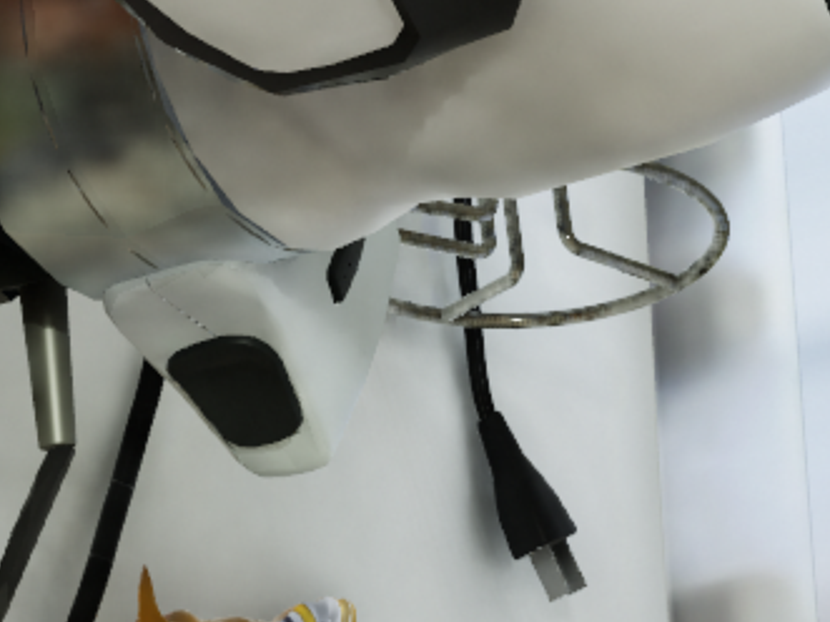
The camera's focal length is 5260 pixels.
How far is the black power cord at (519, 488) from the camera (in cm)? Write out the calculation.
Physical size ≈ 7.4 cm
Opposite edges: (469, 382), (569, 594)
Apparent size = √((569 − 469)² + (594 − 382)²) = 234 px
Distance from the camera = focal length × physical size ÷ apparent size = 5260 × 7.4 ÷ 234 = 166.3 cm
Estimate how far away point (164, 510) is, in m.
1.499
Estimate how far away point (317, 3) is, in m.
0.905
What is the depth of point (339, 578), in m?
1.571
